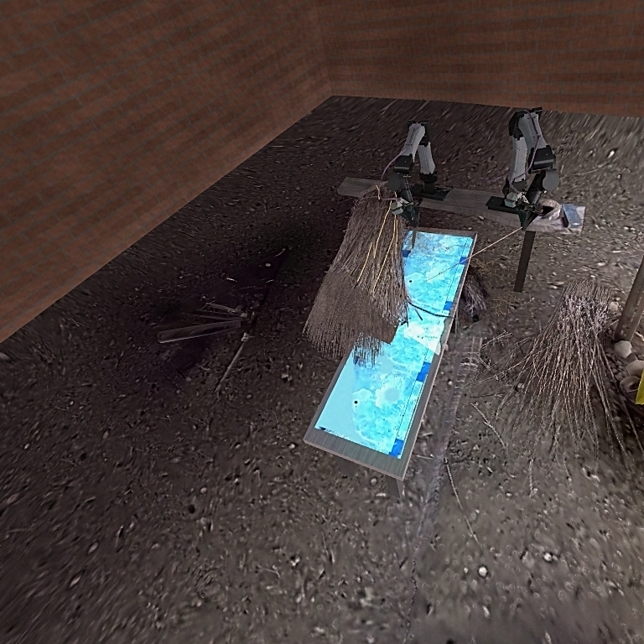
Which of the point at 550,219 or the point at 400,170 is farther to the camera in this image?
the point at 550,219

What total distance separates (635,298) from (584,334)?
0.961ft

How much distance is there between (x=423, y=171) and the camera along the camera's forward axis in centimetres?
193.8

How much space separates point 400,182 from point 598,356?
1.212 metres

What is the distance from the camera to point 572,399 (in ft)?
5.503

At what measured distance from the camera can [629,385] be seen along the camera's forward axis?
1639 mm

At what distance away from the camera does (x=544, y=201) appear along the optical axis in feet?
5.855

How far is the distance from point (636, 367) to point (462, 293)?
2.612 feet

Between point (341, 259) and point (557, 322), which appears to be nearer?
point (341, 259)

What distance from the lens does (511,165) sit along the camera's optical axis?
5.572 ft

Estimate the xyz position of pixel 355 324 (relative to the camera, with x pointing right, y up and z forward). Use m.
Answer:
(0.131, -0.012, 1.521)

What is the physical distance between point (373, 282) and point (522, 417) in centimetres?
88.2

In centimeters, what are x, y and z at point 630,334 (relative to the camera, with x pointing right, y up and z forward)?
(140.5, -5.9, 175.5)

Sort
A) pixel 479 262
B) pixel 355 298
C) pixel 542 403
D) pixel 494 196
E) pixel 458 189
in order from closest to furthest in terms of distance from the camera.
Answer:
pixel 355 298 → pixel 542 403 → pixel 494 196 → pixel 458 189 → pixel 479 262

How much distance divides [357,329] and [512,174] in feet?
3.274

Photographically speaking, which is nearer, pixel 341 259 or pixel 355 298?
pixel 355 298

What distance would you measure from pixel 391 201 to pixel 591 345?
3.880 feet

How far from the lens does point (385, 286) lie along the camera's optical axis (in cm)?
159.3

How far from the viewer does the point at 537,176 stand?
1.446 m

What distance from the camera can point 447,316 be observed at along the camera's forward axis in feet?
4.742

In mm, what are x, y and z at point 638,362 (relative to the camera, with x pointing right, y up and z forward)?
(1391, -179, 1691)

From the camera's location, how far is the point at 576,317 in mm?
1913

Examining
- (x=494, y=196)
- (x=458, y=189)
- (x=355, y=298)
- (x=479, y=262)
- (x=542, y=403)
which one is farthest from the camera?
(x=479, y=262)
